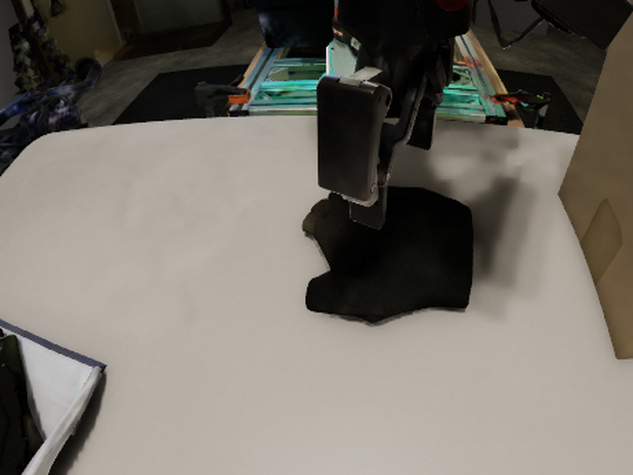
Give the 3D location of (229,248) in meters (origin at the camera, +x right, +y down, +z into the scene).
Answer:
(-0.076, 0.010, 0.341)

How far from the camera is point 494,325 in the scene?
267 mm

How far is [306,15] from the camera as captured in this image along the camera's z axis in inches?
31.79

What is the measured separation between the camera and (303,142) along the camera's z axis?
0.437m

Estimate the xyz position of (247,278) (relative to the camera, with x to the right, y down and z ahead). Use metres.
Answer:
(-0.056, 0.033, 0.317)

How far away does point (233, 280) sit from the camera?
0.318 meters

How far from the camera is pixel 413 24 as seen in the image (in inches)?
6.09

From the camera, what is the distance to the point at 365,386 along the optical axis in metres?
0.249

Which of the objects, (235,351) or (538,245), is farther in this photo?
(538,245)

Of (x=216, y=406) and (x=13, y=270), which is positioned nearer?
(x=216, y=406)

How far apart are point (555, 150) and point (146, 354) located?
18.40 inches

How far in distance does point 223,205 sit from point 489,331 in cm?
26.4

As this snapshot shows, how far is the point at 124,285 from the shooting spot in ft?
1.060

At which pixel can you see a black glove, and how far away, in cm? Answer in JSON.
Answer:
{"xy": [380, 277], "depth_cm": 28.0}

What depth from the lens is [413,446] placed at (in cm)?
21.7

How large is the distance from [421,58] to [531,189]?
231mm

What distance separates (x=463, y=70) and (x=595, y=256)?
0.616 metres

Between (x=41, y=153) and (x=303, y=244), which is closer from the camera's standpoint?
(x=303, y=244)
